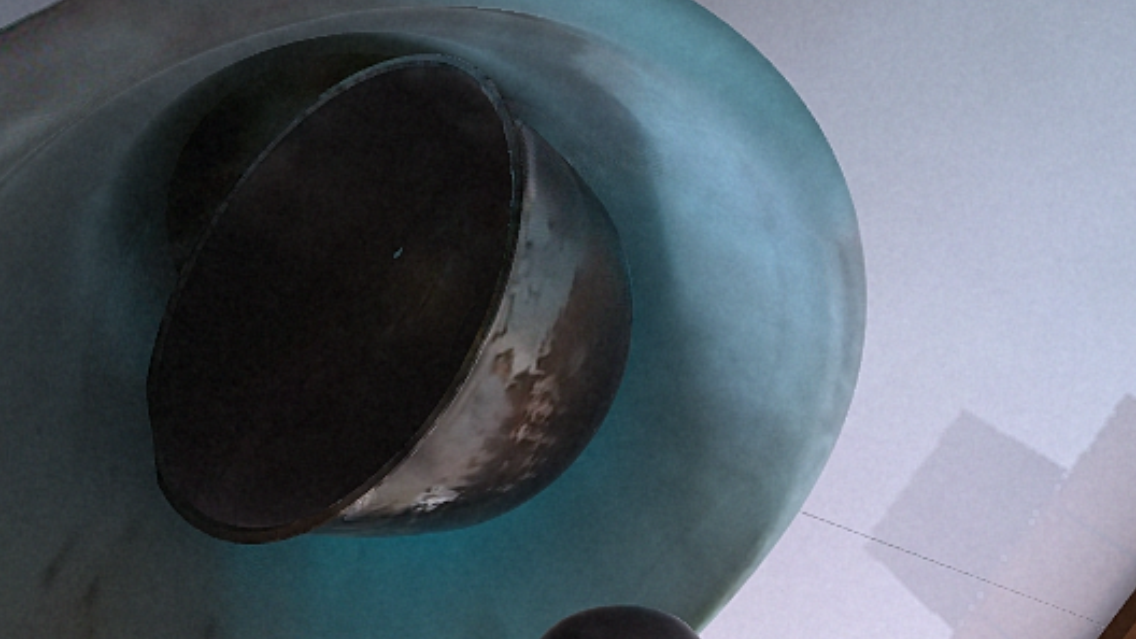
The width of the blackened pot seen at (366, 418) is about 24.1cm.
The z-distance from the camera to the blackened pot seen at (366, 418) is 43.1cm.
